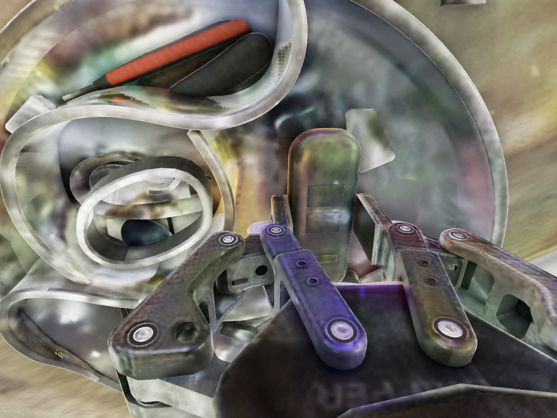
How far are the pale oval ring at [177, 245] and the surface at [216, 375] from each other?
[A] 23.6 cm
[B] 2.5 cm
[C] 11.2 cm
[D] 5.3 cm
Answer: C
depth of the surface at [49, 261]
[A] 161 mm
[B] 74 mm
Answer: A
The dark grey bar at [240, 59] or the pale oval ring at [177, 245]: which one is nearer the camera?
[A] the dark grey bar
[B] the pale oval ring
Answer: A
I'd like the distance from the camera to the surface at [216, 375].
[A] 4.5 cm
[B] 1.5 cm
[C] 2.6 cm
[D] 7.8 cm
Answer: D
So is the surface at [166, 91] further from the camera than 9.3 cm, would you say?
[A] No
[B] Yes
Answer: B
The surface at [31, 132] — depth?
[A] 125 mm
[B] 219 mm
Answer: A
